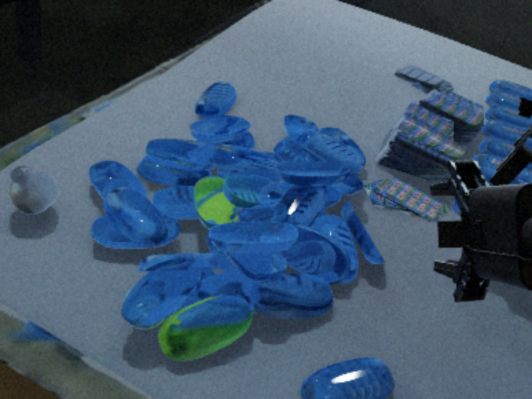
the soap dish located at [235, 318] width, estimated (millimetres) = 59
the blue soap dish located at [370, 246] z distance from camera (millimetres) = 955
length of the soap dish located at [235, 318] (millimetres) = 109
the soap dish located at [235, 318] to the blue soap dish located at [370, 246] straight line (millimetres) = 222
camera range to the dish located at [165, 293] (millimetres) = 849
